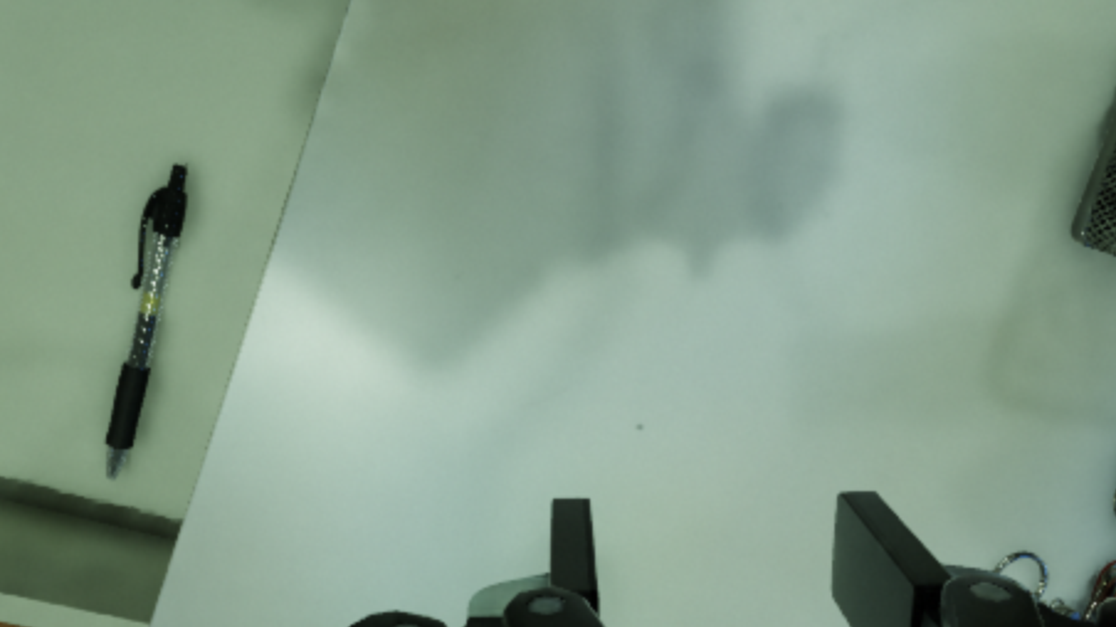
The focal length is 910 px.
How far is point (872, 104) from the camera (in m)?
0.289
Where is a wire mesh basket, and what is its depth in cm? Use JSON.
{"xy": [1097, 211], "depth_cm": 31.5}
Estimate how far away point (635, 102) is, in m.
0.273
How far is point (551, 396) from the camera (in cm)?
29.9
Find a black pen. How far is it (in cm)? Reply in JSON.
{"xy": [164, 250], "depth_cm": 37.9}
